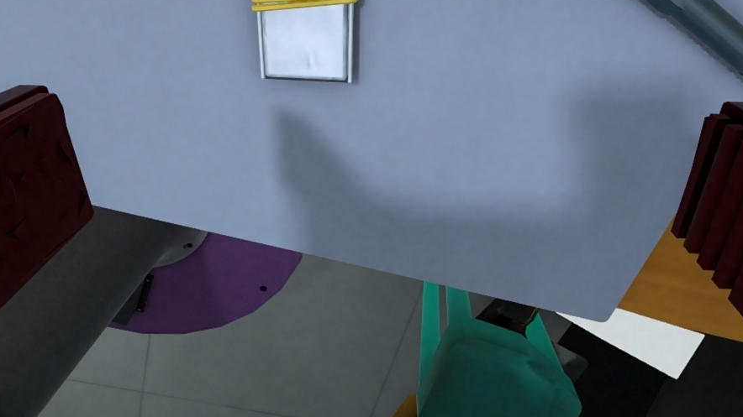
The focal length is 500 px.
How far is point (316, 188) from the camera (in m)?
0.149
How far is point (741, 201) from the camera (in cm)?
6.5
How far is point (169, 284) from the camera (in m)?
0.845
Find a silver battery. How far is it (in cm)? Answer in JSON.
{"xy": [328, 59], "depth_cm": 12.7}
